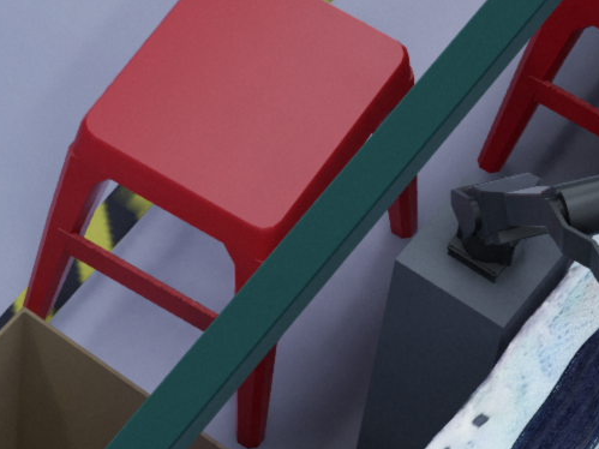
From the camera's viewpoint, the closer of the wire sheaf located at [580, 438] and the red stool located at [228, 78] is the wire sheaf.
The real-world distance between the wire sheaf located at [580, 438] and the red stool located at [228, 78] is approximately 84 centimetres.
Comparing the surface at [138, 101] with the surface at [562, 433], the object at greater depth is the surface at [138, 101].
